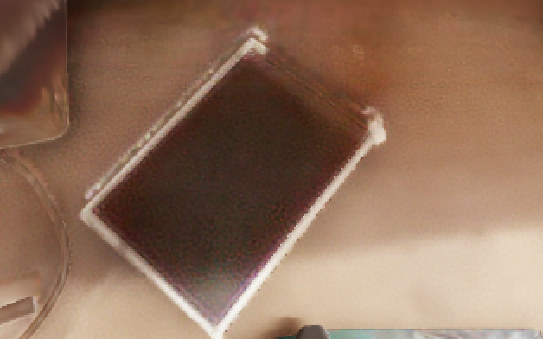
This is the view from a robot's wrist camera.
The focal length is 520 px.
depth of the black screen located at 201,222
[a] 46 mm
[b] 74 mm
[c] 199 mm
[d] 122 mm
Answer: d
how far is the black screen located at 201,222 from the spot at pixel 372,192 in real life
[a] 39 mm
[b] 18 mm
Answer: a
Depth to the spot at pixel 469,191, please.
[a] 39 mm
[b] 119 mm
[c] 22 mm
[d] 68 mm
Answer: b
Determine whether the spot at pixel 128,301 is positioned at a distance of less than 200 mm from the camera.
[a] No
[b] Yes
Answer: b
